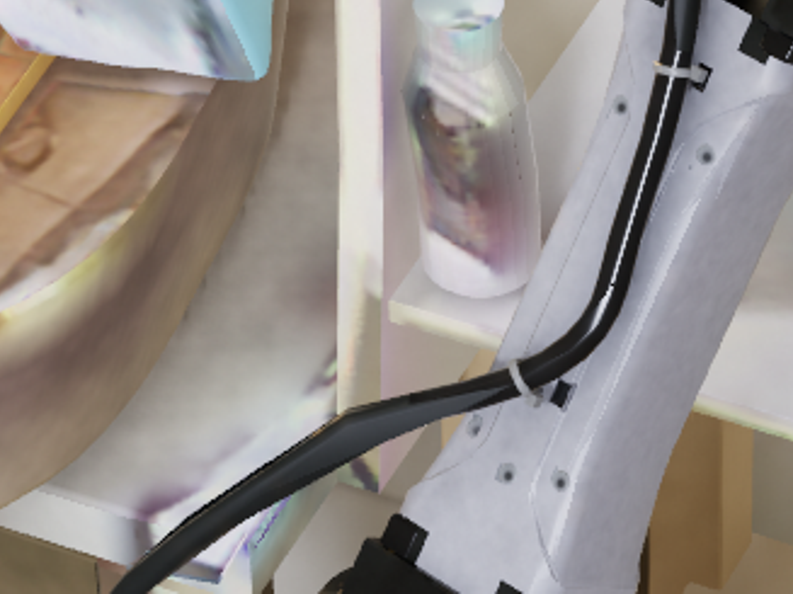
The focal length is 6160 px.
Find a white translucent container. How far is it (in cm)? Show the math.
Location: (461, 204)
Edge pixels: (417, 182), (536, 167)
Size in pixels = √((536 - 417)² + (182 - 167)²) = 120 px
Actual size ≈ 4.3 cm
Depth = focal length × actual size / size in pixels = 6160 × 4.3 / 120 = 220.7 cm
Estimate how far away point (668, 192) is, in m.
1.785
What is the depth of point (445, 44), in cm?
216.2
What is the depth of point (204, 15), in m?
2.220
